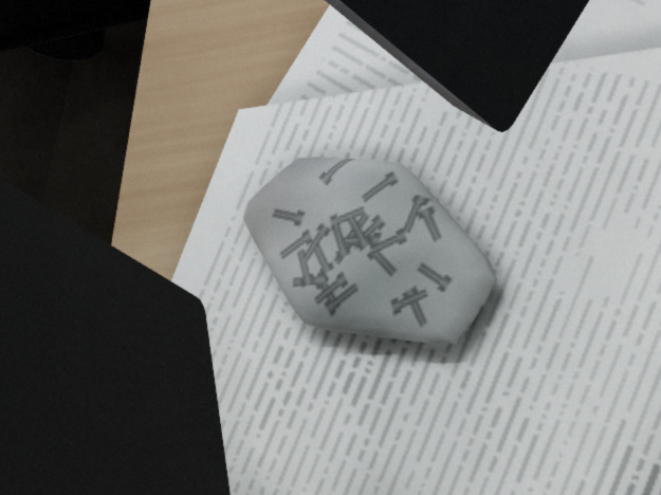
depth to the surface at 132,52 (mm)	1968
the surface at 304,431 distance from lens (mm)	741
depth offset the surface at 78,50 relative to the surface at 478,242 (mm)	1237
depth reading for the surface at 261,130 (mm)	796
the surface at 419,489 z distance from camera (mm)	707
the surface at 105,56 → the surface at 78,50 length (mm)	32
